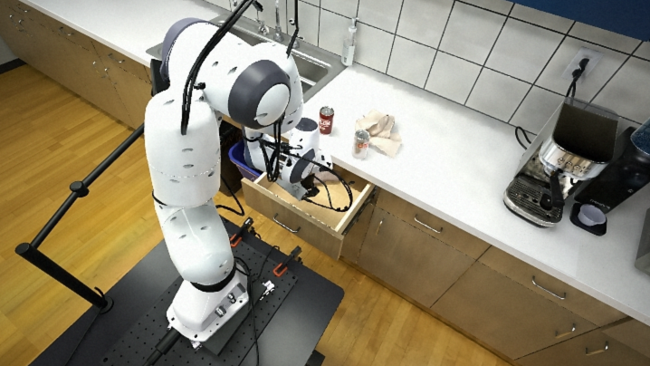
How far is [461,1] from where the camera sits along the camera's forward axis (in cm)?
121.2

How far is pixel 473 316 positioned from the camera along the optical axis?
1.47 m

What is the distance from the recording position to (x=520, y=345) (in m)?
1.41

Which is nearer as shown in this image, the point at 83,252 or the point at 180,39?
the point at 180,39

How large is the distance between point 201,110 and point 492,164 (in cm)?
114.9

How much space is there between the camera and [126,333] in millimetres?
870

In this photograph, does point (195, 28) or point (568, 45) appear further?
point (568, 45)

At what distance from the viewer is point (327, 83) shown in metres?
1.51

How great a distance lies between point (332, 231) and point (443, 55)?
91.4 cm

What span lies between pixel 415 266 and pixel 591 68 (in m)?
1.01

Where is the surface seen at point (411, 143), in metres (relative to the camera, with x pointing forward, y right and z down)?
(1.295, 0.350, -0.160)

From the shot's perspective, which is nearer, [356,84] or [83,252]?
[356,84]

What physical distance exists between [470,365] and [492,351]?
14.5 centimetres

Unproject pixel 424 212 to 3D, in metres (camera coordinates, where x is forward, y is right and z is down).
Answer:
(1.195, 0.370, 0.109)

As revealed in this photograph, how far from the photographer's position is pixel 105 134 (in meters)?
2.37

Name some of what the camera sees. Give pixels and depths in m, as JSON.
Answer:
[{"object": "black coffee equipment", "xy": [599, 232], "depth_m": 1.067}, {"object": "cabinet door", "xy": [524, 326], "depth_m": 1.306}, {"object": "espresso machine", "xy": [587, 130], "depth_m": 0.951}]

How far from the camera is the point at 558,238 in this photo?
1.06 metres

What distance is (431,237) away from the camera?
1.27 m
